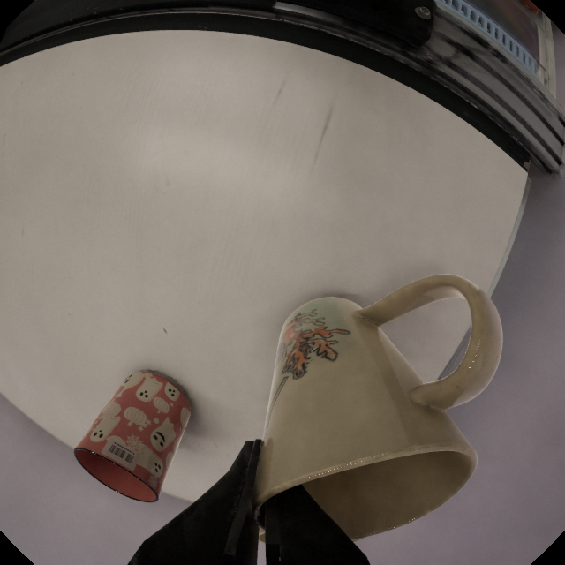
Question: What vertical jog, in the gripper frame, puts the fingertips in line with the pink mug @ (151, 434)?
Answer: down by 4.0 centimeters

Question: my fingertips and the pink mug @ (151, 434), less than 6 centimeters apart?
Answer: no

